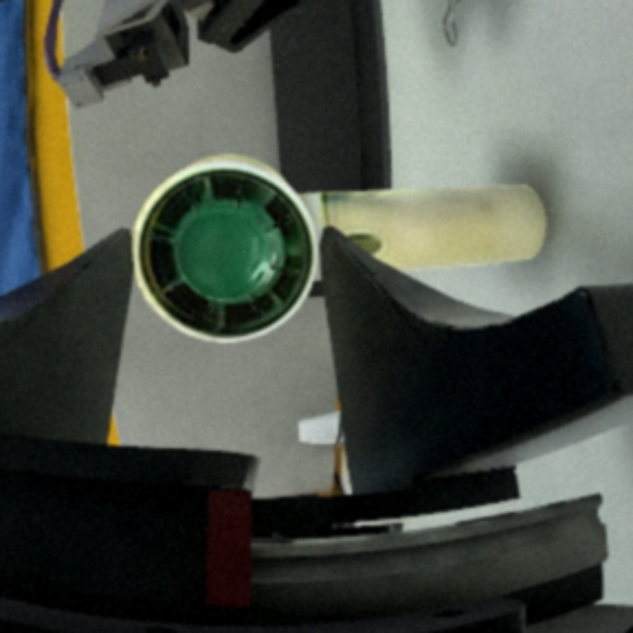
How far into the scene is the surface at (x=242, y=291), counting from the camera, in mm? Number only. 153
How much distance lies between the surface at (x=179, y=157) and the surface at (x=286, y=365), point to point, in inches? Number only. 10.7
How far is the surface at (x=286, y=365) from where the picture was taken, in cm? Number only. 57.8
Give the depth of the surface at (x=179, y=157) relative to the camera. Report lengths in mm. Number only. 467
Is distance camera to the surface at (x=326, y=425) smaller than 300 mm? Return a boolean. False
